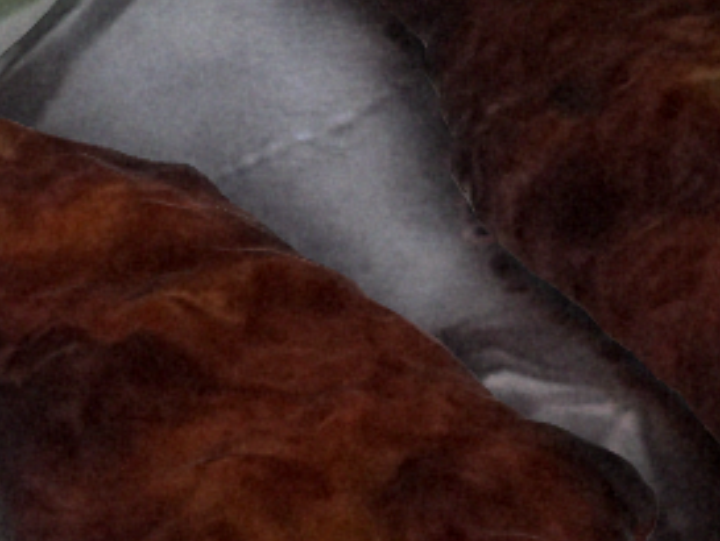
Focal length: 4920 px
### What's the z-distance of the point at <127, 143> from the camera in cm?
45.9

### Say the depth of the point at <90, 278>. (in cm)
42.9

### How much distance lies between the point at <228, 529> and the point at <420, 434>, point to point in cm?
2.0

